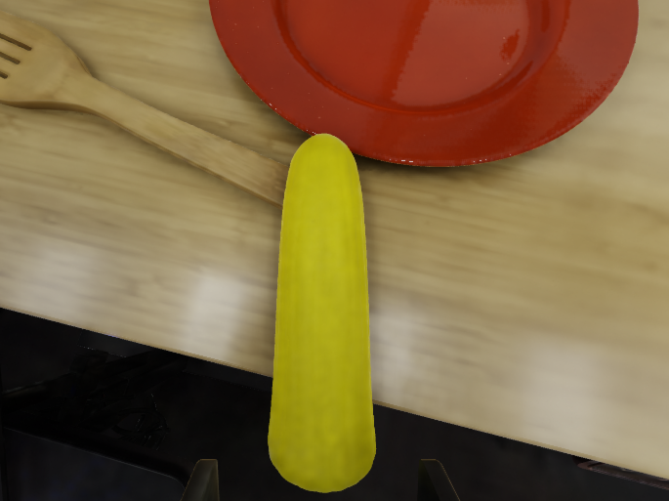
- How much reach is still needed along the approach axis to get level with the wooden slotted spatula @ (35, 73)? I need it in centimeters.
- 8.9 cm
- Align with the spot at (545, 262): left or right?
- right
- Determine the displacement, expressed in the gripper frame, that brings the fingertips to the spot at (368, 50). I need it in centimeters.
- 3.6 cm right, 19.7 cm up and 9.8 cm forward
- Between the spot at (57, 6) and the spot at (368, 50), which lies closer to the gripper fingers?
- the spot at (368, 50)
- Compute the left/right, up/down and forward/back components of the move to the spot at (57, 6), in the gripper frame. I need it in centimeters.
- 18.0 cm left, 23.6 cm up and 11.8 cm forward
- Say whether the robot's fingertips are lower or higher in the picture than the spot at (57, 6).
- lower
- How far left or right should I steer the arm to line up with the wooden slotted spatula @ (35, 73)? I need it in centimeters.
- 17.4 cm left
